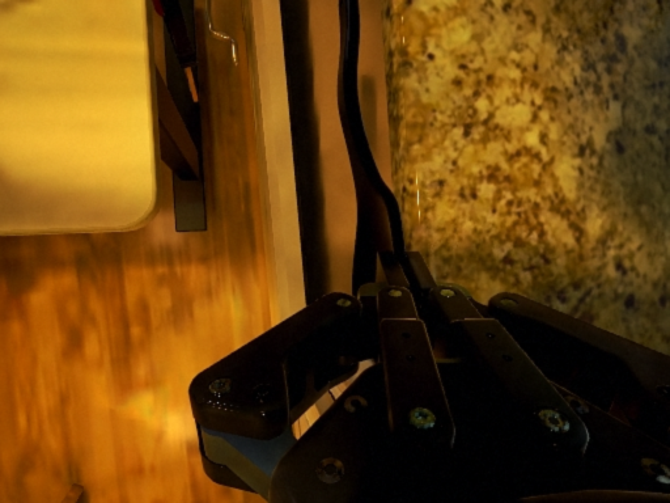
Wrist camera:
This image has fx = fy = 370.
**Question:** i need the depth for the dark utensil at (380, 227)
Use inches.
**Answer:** 7.6 in.

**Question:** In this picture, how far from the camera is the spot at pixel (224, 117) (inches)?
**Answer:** 42.1 in.

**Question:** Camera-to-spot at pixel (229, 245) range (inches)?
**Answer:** 42.6 in.

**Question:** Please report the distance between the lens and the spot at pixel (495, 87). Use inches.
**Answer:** 10.0 in.

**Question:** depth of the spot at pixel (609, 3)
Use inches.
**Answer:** 10.9 in.

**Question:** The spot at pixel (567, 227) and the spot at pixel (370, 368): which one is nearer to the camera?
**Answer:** The spot at pixel (370, 368).

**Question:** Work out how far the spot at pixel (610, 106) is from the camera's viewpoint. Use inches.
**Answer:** 11.1 in.

